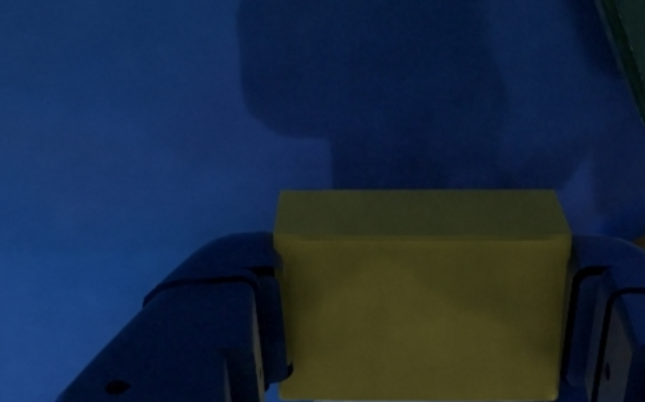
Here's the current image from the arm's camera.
The range from the camera to the point at (397, 340) is 9.3 cm.
Measured in 3D, the distance from the yellow toy brick at (428, 329) to the point at (143, 373) is 2.7 cm.
In this image, the depth of the point at (63, 320) is roughly 12.8 cm.
